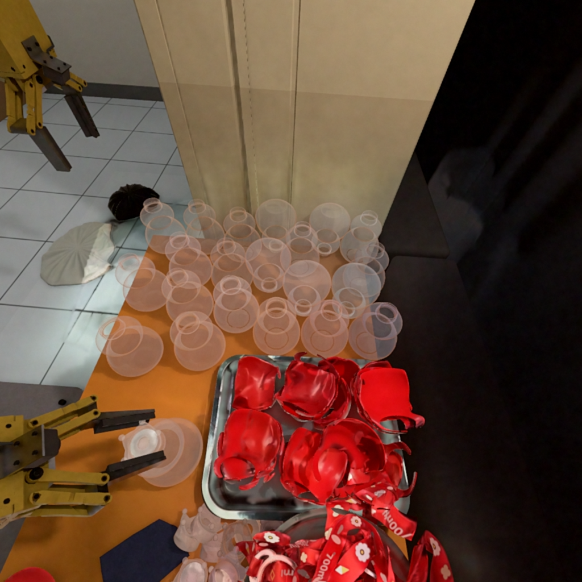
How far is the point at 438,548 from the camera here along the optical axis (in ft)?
1.20

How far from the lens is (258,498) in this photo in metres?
0.46

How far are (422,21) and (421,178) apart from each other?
2.222 ft

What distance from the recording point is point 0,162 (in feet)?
4.70

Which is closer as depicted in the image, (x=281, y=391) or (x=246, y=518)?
(x=246, y=518)

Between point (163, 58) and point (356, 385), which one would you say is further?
point (163, 58)

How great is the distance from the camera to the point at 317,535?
1.411ft

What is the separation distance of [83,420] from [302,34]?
0.62 m

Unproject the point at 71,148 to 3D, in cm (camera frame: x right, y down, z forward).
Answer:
(-118.7, -77.1, 152.9)

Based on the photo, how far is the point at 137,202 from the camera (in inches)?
48.57

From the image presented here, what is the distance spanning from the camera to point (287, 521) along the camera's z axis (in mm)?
400

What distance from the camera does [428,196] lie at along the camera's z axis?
98.6 centimetres

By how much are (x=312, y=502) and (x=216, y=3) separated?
2.435 ft

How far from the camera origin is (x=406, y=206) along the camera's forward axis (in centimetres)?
95.3

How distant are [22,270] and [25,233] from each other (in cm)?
20.7

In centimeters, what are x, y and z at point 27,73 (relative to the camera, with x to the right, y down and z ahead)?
(-35.0, -28.8, 37.4)

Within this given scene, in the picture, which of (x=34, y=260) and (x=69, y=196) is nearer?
(x=34, y=260)
